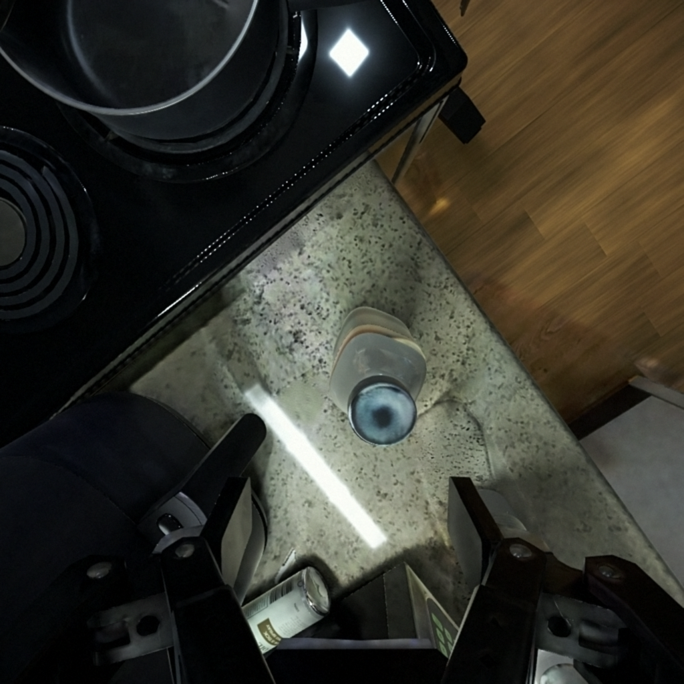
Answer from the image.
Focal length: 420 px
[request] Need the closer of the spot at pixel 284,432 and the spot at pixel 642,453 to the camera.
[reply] The spot at pixel 284,432.
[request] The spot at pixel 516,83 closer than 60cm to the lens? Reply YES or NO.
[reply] NO
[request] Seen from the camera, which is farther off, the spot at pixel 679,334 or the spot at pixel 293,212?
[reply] I'd go with the spot at pixel 679,334.
